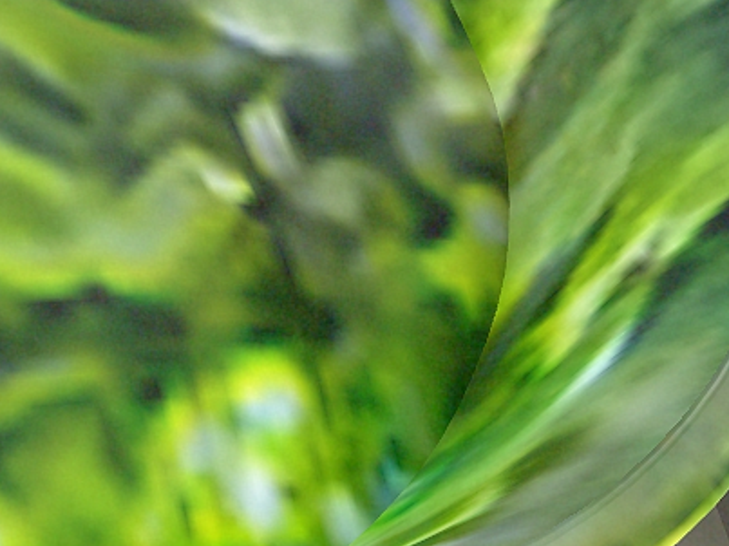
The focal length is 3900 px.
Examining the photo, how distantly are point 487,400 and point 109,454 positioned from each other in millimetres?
53

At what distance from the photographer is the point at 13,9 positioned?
48.8 cm

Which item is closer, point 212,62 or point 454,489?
point 454,489

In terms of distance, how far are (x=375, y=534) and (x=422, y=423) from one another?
22 millimetres

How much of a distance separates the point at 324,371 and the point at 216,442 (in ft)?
0.069

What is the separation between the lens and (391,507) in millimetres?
471

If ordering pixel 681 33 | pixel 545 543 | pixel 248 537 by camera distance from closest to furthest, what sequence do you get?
1. pixel 545 543
2. pixel 248 537
3. pixel 681 33

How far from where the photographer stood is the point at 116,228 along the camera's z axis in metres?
0.471

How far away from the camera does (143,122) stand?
1.596 feet

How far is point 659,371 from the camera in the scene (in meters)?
0.451

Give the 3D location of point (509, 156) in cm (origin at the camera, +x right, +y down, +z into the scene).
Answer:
(1.9, -1.5, 51.0)

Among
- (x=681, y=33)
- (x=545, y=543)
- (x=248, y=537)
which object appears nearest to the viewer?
(x=545, y=543)

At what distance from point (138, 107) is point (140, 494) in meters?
0.059

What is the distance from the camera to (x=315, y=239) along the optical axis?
487 millimetres

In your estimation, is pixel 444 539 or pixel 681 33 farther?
pixel 681 33

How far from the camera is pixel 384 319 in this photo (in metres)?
0.486

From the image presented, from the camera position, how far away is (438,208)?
501 millimetres

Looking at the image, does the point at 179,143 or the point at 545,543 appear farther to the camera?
the point at 179,143

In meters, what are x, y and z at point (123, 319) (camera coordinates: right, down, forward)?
(-0.029, 0.005, 0.463)

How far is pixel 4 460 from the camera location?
44.7cm

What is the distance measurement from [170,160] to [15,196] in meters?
0.024

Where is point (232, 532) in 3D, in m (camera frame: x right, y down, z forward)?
(-0.015, 0.030, 0.457)
